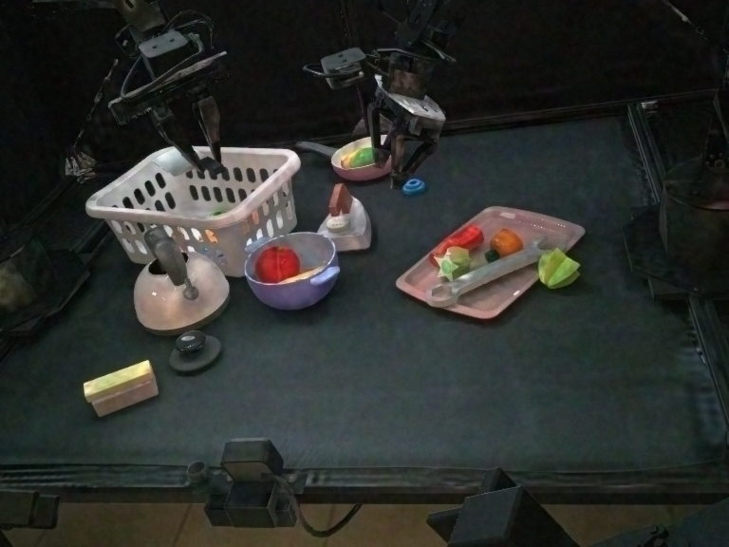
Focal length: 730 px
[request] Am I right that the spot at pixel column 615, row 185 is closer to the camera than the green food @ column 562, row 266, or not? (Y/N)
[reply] N
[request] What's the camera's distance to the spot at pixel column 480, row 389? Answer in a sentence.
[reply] I'd say 736 mm.
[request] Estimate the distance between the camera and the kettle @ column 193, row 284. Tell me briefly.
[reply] About 908 mm.
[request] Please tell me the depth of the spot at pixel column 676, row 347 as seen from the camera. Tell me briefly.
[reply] 732 mm.
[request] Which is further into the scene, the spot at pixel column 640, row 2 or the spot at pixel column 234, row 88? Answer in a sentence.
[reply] The spot at pixel column 234, row 88 is further away.
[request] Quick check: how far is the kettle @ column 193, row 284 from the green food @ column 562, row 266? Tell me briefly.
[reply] Close to 444 mm.
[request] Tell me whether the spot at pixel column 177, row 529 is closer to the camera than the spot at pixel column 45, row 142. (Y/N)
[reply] N
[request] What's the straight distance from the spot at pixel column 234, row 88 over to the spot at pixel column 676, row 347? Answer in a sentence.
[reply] I'd say 879 mm.
